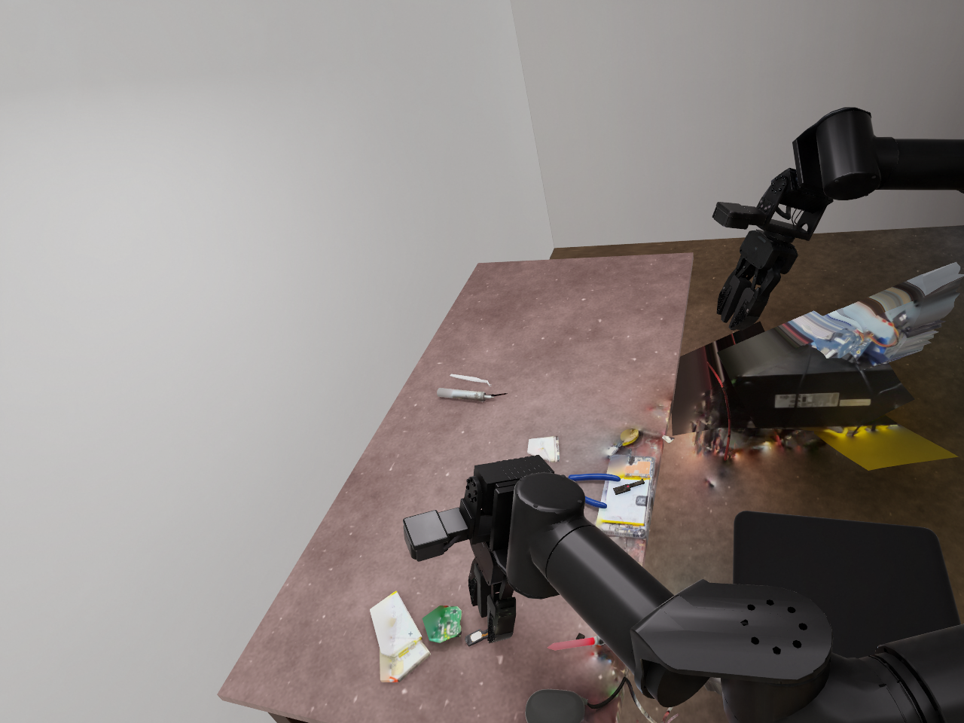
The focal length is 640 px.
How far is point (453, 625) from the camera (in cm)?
90.7
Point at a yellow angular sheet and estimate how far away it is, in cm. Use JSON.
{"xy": [880, 450], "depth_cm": 147.0}
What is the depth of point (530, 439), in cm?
118.8
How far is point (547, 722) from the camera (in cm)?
76.7
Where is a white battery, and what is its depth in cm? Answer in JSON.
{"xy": [387, 619], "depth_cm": 94.5}
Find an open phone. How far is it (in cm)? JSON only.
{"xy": [618, 511], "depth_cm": 101.0}
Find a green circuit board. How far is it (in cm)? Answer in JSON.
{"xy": [434, 626], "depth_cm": 91.3}
